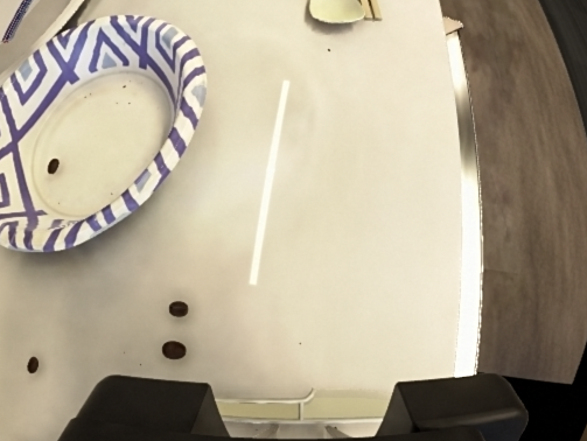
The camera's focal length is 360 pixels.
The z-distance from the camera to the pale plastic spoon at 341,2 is 225 millimetres.
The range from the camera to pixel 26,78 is 173 millimetres.
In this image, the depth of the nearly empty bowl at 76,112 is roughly 197 millimetres.
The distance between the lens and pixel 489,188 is 1134 millimetres.
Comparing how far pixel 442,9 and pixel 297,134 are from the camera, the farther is pixel 442,9.
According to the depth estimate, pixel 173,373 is 154 millimetres from the camera.
